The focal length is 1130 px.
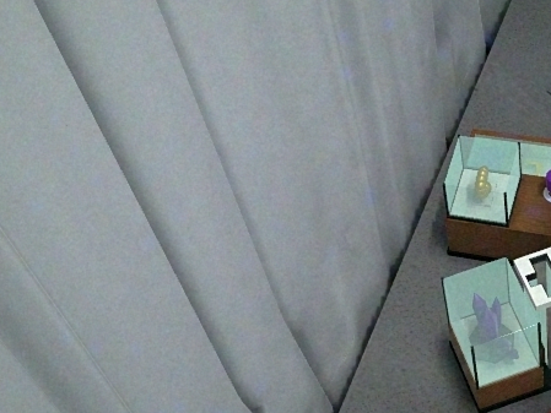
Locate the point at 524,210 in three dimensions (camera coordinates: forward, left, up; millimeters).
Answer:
(1405, -314, -4)

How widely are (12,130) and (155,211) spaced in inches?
8.74

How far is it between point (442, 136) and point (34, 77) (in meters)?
0.976

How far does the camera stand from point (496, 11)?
183.1 cm

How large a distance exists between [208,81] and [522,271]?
47.0 cm

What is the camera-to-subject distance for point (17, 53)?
2.417 ft

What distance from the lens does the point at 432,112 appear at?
5.138 feet

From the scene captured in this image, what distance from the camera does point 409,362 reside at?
4.605 ft

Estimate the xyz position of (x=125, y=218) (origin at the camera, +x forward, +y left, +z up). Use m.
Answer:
(0.901, 0.118, -0.010)

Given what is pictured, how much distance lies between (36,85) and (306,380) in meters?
0.672

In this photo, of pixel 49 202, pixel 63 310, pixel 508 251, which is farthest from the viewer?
pixel 508 251

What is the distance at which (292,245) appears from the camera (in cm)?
120.3

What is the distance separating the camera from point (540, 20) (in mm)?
1701

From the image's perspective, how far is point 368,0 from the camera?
1.264 m

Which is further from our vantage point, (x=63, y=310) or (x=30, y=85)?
(x=63, y=310)

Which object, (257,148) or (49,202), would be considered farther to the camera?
(257,148)

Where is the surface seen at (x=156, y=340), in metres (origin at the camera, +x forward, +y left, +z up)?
(0.991, 0.103, -0.117)

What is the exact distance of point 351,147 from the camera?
130.2 centimetres

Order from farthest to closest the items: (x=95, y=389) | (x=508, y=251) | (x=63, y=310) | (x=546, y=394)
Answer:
(x=508, y=251) → (x=546, y=394) → (x=95, y=389) → (x=63, y=310)

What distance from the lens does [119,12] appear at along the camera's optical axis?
0.814 m

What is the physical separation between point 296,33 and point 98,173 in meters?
0.331

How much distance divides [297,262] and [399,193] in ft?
1.052

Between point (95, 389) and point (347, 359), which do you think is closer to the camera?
point (95, 389)
